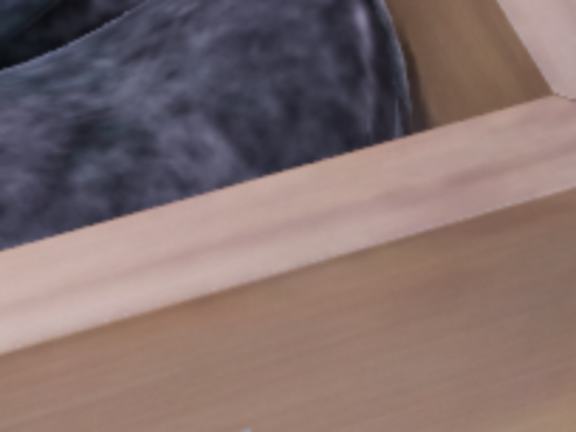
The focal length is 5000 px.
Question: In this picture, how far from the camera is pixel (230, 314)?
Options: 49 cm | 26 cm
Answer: 49 cm

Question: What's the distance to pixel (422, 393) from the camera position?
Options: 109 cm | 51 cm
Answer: 51 cm

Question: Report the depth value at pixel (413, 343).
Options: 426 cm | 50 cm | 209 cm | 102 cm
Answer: 50 cm

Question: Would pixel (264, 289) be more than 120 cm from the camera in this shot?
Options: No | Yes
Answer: No

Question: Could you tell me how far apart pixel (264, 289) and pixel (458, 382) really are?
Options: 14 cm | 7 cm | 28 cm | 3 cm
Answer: 3 cm

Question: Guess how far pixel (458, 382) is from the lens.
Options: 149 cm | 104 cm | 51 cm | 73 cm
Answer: 51 cm

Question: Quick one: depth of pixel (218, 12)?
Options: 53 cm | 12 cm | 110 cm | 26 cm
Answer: 53 cm

